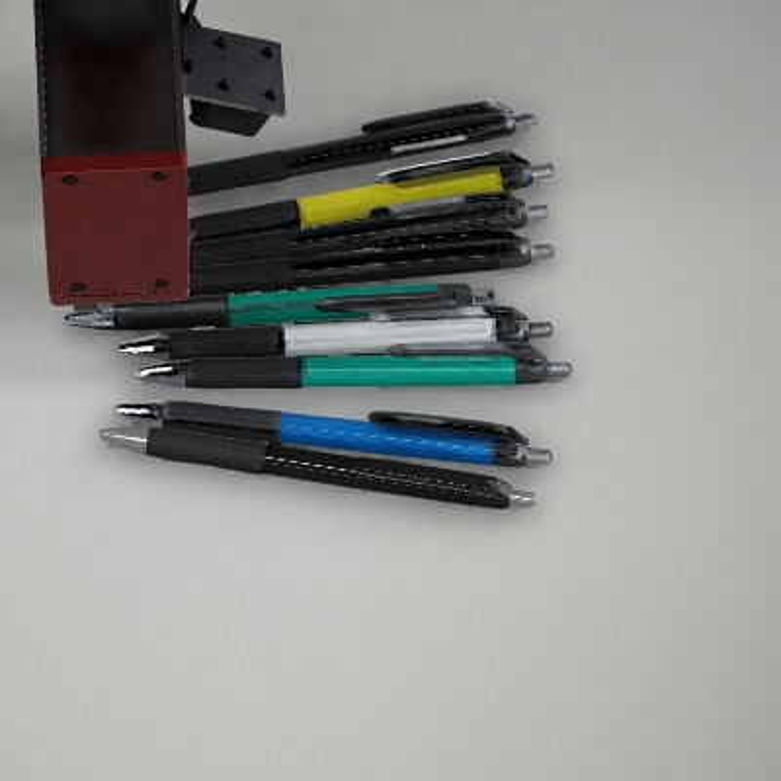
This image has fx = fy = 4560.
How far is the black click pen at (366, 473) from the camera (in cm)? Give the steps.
Actual size ≈ 12.8 cm
Edge pixels: (146, 441), (534, 498)
Apparent size = √((534 - 146)² + (498 - 441)²) = 392 px
Distance from the camera = focal length · actual size / apparent size = 4560 · 12.8 / 392 = 148.9 cm
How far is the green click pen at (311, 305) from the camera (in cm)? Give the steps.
Actual size ≈ 14.4 cm
Edge pixels: (64, 319), (495, 295)
Apparent size = √((495 - 64)² + (319 - 295)²) = 432 px
Distance from the camera = focal length · actual size / apparent size = 4560 · 14.4 / 432 = 152.0 cm
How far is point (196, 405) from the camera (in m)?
1.499
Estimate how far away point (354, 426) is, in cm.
149.2
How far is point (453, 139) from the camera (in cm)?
156.3
